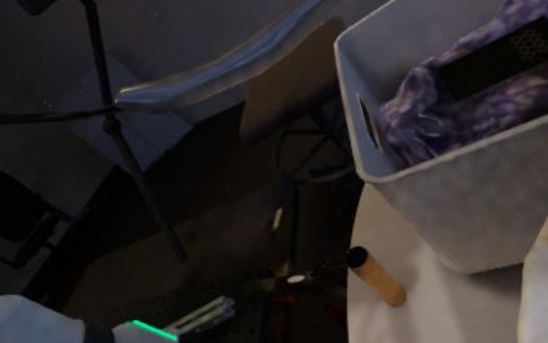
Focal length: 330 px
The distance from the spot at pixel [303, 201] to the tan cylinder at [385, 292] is 136 cm.
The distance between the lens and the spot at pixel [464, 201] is 25 cm.
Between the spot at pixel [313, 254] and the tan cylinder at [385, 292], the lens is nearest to the tan cylinder at [385, 292].
